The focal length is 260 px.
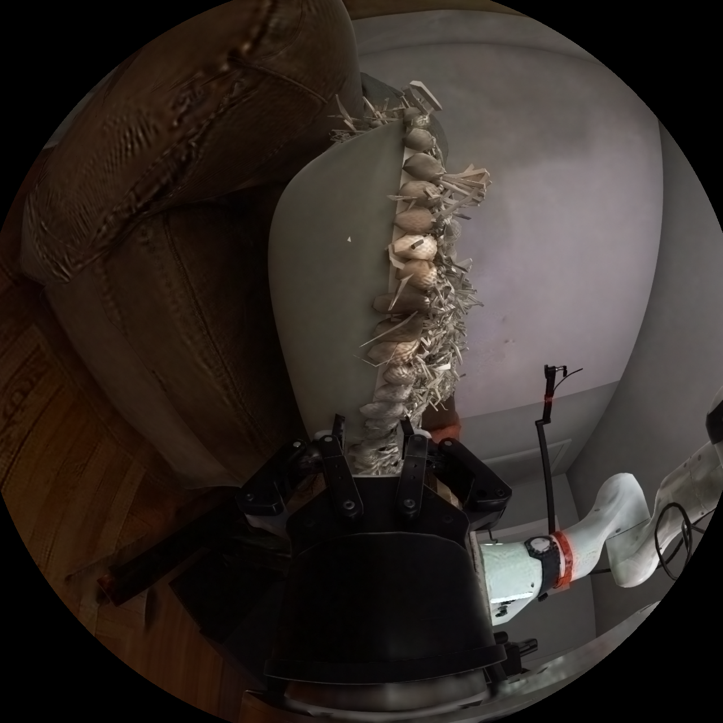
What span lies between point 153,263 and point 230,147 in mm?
148

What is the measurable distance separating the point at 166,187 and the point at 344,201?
0.217m

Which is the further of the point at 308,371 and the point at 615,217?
the point at 615,217

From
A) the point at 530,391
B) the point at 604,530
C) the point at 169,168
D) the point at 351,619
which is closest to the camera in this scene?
the point at 351,619

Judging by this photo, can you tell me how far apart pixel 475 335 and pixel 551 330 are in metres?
0.515

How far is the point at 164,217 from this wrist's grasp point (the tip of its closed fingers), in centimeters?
31.1

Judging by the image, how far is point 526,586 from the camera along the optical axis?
255mm

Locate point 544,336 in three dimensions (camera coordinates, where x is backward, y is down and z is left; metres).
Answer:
(-1.334, -0.153, -1.112)

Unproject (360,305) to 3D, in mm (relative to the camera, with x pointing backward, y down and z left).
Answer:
(-123, -26, 1)

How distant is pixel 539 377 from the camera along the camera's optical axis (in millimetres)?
1549

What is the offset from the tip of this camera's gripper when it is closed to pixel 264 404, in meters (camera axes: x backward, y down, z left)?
(-0.174, 0.019, 0.154)

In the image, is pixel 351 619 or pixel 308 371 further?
pixel 308 371

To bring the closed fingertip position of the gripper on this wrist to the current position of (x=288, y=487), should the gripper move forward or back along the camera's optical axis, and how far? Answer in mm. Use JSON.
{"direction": "back", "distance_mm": 67}

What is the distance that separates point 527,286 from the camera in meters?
1.152

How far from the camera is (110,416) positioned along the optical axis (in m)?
0.424

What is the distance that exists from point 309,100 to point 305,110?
1.4 centimetres

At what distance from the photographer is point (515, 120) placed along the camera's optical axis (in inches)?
25.13

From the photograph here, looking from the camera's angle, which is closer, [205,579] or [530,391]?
[205,579]

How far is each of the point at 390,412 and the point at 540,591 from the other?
0.469 metres

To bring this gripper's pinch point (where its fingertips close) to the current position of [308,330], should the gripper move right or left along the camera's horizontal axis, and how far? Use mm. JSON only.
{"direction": "left", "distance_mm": 39}

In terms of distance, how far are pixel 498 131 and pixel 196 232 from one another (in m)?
1.195

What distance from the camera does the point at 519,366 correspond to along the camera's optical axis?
4.933 feet

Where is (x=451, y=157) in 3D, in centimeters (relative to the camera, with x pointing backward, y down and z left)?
(-81.7, -83.9, -36.8)

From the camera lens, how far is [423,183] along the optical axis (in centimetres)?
8.4

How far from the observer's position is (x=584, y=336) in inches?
50.81

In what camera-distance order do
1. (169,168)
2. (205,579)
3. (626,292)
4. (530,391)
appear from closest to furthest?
(169,168) < (205,579) < (626,292) < (530,391)

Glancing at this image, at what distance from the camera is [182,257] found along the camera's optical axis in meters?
0.238
